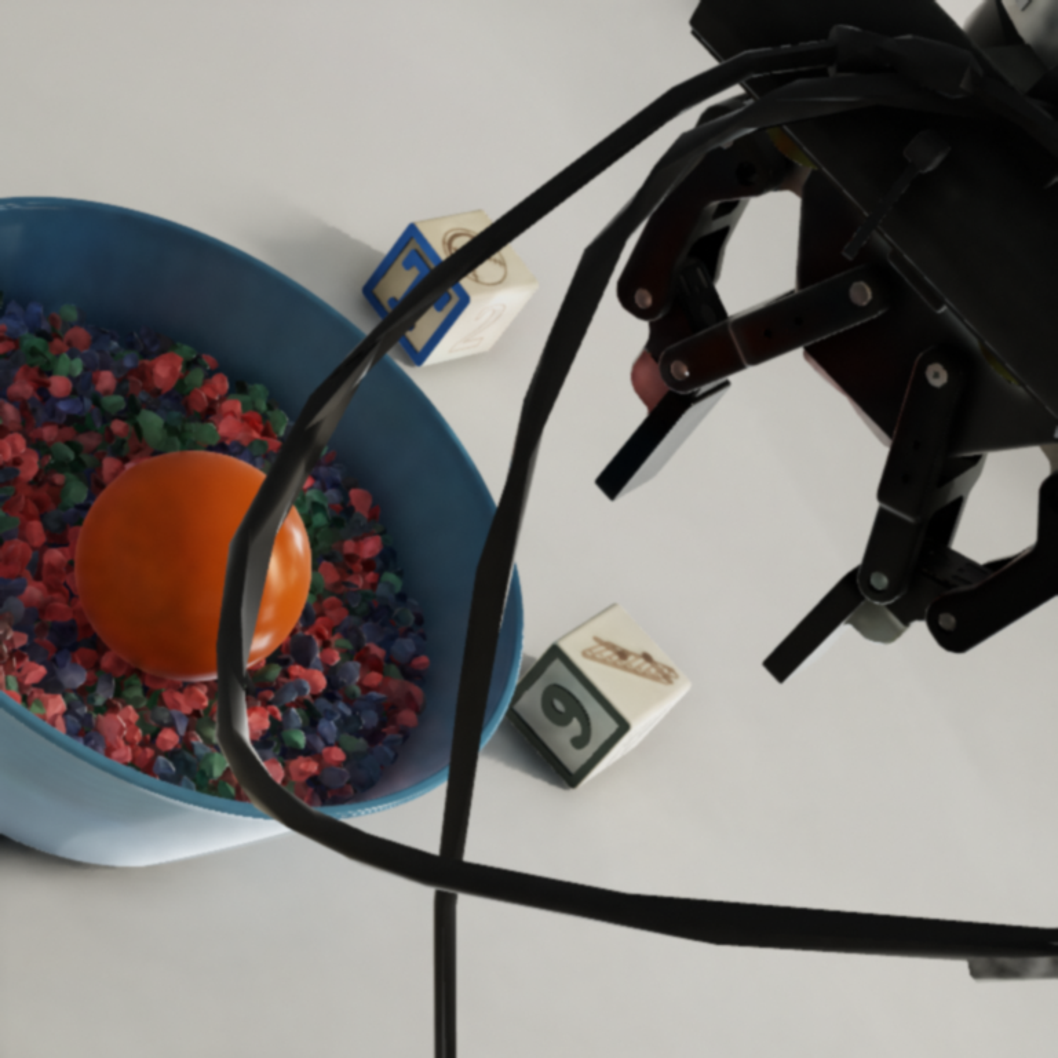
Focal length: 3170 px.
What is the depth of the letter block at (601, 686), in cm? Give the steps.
Physical size ≈ 4.2 cm
Opposite edges: (534, 749), (652, 640)
Apparent size = √((652 - 534)² + (749 - 640)²) = 161 px
Distance from the camera = focal length × physical size / apparent size = 3170 × 4.2 / 161 = 82.7 cm
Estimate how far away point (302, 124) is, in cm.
93.9
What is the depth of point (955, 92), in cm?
60.2
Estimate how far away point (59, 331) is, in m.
0.763
